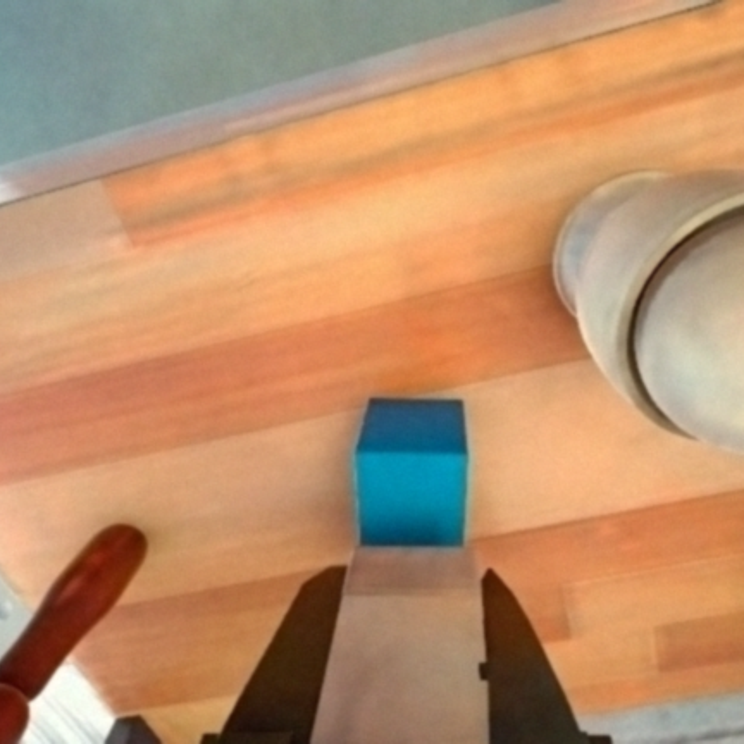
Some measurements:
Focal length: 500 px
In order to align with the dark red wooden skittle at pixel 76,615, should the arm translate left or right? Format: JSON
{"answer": "left"}
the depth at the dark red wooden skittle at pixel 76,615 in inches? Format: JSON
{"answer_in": 5.6}
